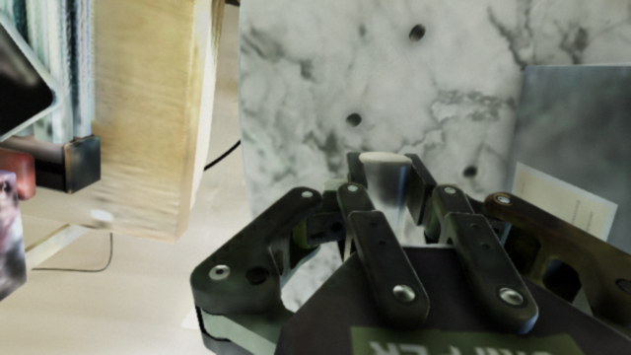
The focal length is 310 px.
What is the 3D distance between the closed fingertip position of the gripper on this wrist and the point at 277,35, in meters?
0.102

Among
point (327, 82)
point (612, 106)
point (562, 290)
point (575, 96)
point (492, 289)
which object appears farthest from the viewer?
point (327, 82)

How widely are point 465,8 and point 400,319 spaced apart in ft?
0.617

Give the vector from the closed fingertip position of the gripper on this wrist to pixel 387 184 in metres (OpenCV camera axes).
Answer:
(-0.001, 0.008, -0.023)

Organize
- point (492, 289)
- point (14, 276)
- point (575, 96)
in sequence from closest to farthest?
point (492, 289), point (575, 96), point (14, 276)

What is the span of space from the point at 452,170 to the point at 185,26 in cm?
21.0

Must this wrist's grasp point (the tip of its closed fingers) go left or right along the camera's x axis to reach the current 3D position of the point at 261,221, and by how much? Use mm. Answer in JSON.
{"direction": "left", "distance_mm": 53}

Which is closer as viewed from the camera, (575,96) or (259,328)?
(259,328)

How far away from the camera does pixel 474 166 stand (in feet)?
0.706

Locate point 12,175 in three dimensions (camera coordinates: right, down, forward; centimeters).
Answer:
(-19.6, -0.2, 20.2)

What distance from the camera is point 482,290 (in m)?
0.075

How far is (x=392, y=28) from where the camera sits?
0.188 metres

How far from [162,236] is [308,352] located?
0.242 metres

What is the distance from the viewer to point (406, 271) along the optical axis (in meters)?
0.079

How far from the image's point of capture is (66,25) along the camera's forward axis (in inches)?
7.60

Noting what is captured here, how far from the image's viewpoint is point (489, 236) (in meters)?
0.093

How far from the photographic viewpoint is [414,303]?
70 millimetres

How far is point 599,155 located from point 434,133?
0.086m

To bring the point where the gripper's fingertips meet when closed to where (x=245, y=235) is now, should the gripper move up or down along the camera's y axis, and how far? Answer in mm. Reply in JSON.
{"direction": "down", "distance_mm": 23}

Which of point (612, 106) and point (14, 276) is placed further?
point (14, 276)

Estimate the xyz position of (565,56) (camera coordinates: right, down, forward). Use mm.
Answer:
(153, -74, 192)

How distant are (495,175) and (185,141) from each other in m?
0.231

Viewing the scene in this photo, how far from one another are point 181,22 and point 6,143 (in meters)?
0.143

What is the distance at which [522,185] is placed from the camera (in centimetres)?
19.7

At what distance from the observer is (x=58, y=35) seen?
18.9 cm

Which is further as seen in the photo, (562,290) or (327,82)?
(327,82)

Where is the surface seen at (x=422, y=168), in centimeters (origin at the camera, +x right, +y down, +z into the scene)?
(5.0, -0.4, 14.7)
